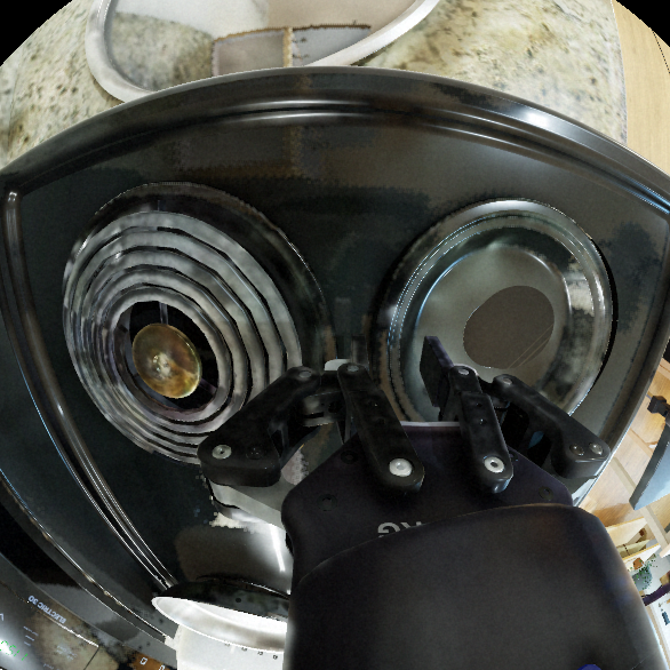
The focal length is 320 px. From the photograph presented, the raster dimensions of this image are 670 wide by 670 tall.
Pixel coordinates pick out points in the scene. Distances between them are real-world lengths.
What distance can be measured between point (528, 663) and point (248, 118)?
0.20 m

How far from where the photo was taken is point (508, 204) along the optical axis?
0.14m

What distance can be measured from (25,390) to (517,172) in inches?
16.78

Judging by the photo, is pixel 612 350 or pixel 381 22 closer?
pixel 381 22

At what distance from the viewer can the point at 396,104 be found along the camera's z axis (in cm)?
12.5

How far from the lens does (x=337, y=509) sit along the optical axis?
65 millimetres

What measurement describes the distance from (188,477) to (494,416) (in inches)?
10.45

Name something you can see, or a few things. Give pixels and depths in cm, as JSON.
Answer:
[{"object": "burner", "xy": [176, 352], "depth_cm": 17.9}, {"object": "silver frying pan", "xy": [264, 614], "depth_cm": 26.7}]

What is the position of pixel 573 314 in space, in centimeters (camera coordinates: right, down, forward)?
(17.4, -2.0, 18.6)

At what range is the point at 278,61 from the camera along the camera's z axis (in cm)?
15.9

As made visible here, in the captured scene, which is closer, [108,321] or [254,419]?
[254,419]

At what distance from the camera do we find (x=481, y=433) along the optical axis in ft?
0.26

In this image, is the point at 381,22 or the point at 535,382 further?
the point at 535,382

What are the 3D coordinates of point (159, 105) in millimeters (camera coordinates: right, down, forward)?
(-96, -129, 124)

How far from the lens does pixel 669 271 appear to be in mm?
141

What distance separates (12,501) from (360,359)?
36.7 centimetres

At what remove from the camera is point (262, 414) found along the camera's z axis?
9.4cm

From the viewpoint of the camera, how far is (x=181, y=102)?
0.12 meters
